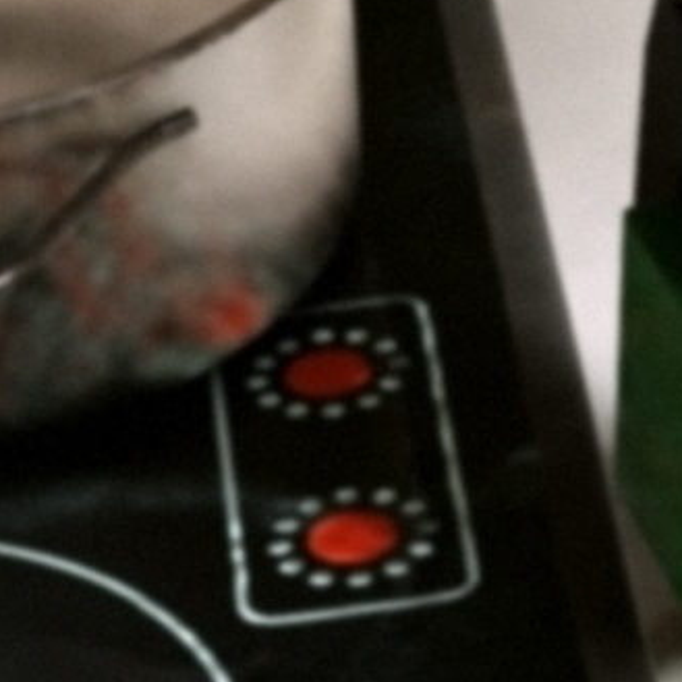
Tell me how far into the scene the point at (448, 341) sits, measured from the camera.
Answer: 66.5 centimetres
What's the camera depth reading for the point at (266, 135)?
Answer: 65.0 centimetres
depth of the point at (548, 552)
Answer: 62.3 centimetres
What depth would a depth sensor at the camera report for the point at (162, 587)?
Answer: 62.5 centimetres
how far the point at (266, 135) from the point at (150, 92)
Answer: 2.3 centimetres
